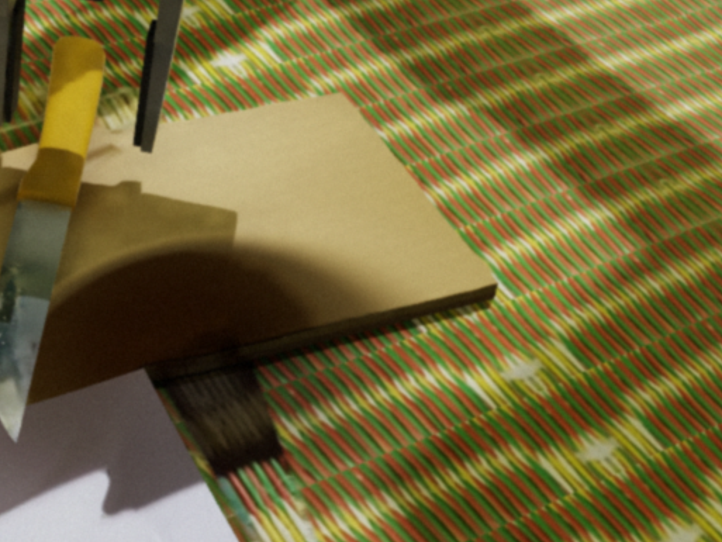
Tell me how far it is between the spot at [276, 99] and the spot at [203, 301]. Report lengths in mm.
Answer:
135
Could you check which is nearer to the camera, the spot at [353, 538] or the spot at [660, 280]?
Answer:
spot at [353, 538]
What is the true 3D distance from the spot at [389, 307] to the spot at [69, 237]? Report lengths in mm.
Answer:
112
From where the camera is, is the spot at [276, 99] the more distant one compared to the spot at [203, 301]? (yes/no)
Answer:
Yes.
